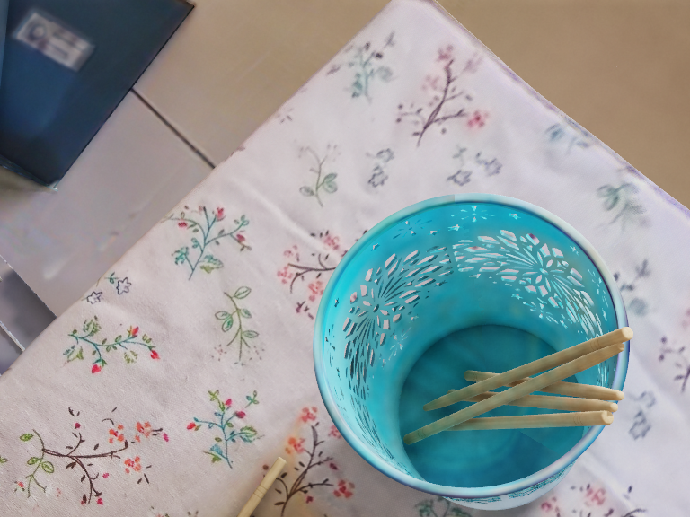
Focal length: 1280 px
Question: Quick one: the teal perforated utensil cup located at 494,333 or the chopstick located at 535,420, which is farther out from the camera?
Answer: The teal perforated utensil cup.

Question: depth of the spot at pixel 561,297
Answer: 608 mm.

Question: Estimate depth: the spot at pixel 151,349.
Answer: 718 mm.

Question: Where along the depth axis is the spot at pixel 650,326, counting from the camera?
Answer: 679 mm.

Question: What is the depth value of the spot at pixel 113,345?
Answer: 721 mm.

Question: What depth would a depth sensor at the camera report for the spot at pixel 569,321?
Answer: 625 mm.

